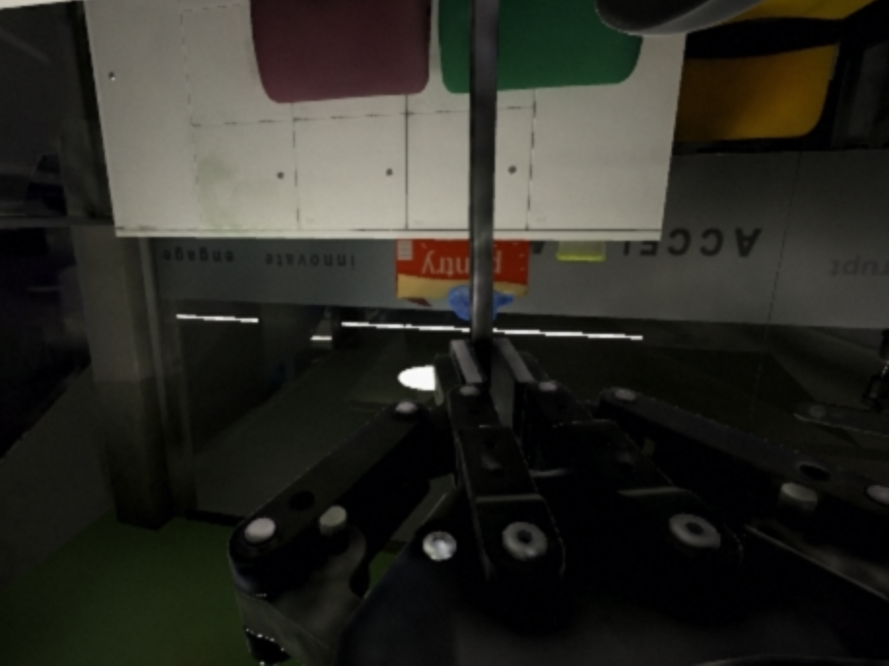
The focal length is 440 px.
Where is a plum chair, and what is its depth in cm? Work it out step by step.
Pixel: (389, 20)
Edge pixels: (253, 42), (430, 30)
Span in pixels = sqrt((430 - 253)^2 + (42 - 30)^2) = 177 px
True span ≈ 47.8 cm
Distance = focal length * true span / span in pixels = 440 * 47.8 / 177 = 118.8 cm
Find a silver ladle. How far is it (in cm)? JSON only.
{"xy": [486, 28], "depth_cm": 12.6}
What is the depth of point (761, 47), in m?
1.41
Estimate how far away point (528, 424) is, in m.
0.12
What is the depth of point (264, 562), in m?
0.07
